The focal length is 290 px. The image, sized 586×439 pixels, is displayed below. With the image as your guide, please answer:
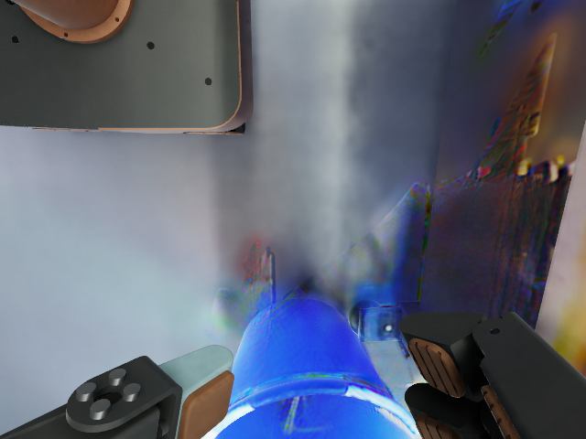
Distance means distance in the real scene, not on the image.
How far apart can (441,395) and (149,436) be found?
0.090 metres

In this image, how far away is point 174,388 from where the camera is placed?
8.1 cm

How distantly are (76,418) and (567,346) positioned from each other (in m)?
0.122

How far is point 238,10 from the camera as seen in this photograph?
0.508 metres

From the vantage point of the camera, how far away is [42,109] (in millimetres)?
542

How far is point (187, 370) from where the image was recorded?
94 millimetres

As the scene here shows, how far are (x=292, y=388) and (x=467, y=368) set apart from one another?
514 mm

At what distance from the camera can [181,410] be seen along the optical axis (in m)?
0.086

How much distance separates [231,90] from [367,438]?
0.944 meters

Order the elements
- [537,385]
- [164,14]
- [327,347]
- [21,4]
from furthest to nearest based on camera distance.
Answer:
1. [327,347]
2. [164,14]
3. [21,4]
4. [537,385]

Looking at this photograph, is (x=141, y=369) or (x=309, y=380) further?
(x=309, y=380)

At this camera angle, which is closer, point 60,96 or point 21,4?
point 21,4

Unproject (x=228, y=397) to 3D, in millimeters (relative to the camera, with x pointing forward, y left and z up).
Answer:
(99, 21, -60)

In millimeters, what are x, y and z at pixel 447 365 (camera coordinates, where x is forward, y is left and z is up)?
(80, -44, -41)

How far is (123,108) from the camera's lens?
544 mm

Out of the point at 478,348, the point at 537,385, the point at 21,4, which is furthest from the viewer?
the point at 21,4

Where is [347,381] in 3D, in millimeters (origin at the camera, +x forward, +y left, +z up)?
(538, -104, -304)

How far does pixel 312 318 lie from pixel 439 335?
2.499 ft

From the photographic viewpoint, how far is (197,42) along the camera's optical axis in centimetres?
52.0

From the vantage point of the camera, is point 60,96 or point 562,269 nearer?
point 562,269

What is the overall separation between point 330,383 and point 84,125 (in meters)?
0.651

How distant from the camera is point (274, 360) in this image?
0.641 metres

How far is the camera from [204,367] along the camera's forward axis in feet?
0.316
